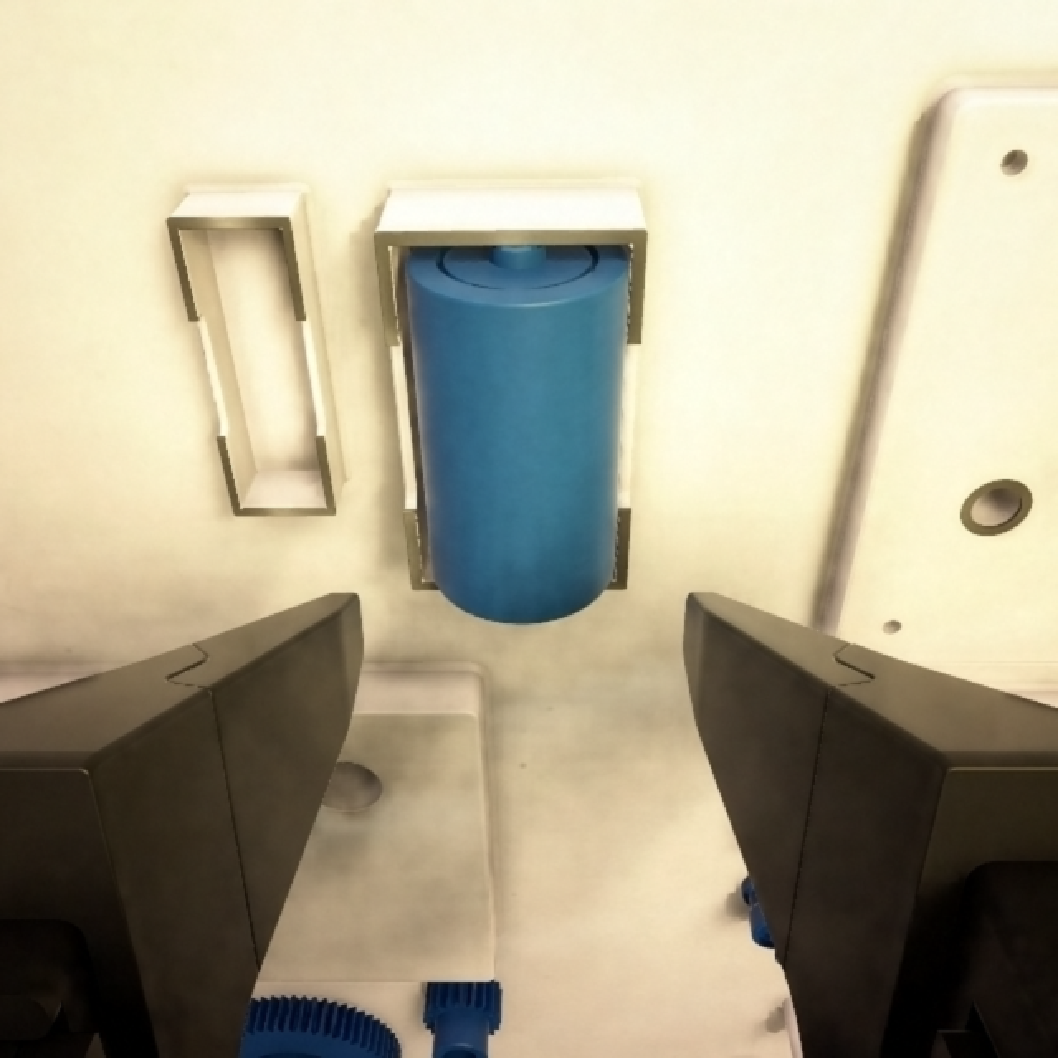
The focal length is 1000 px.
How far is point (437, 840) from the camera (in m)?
0.234
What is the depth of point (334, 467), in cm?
18.0
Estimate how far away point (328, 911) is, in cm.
25.2
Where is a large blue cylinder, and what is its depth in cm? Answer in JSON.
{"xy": [551, 552], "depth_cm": 16.0}
